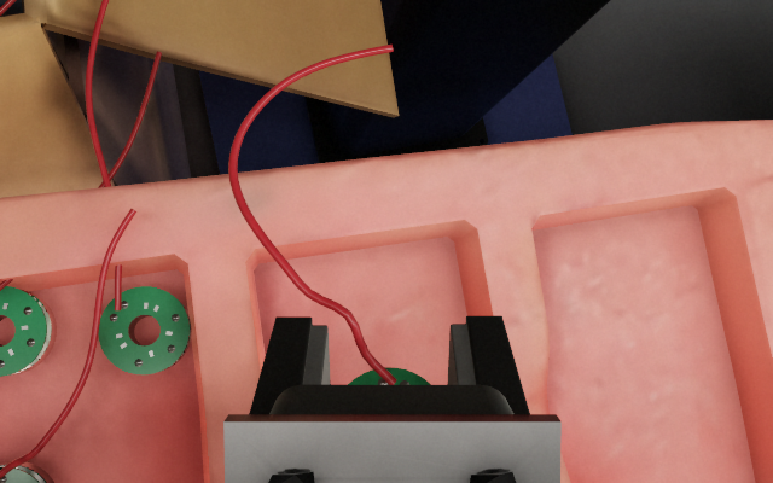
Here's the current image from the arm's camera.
Compared with the fingertips, the green disc at 30,320 sits off to the side by 0.092 m to the left.
The forward offset of the green disc at 30,320 from the gripper's fingertips along the gripper's pointing direction is 0.050 m.
